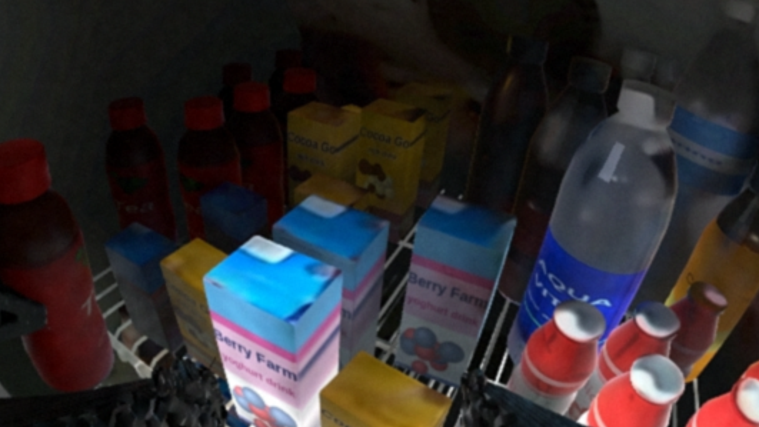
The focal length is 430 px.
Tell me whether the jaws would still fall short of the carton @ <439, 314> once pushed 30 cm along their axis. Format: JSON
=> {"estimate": false}
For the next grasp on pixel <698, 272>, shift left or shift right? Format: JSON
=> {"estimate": "right"}
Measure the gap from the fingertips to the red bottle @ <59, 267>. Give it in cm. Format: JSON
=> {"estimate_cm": 14.9}
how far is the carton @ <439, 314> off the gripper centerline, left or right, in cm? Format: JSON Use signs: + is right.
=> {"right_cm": 3.8}
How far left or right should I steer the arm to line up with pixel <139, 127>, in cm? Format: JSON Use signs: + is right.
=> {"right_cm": -17.9}
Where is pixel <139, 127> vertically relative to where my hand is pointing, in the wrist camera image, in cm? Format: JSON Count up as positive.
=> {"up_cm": 4.8}
